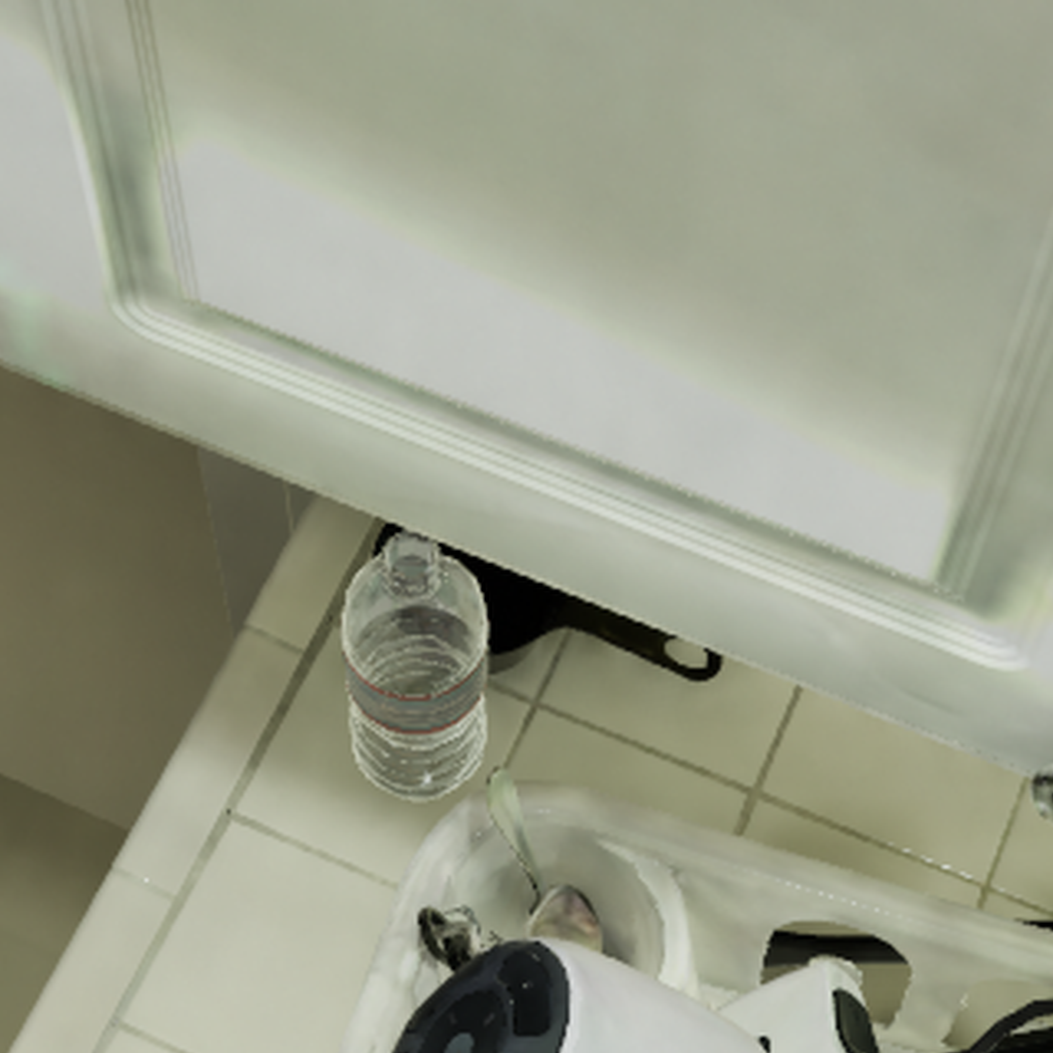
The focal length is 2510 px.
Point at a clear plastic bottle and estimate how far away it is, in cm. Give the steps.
Pixel: (396, 725)
Endpoints: (345, 676), (487, 676)
Apparent span = 487 - 345 = 142 px
True span: about 6.1 cm
Depth = focal length * true span / apparent span = 2510 * 6.1 / 142 = 107.8 cm
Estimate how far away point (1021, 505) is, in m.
0.565
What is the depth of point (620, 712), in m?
1.184
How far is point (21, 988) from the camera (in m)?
2.082
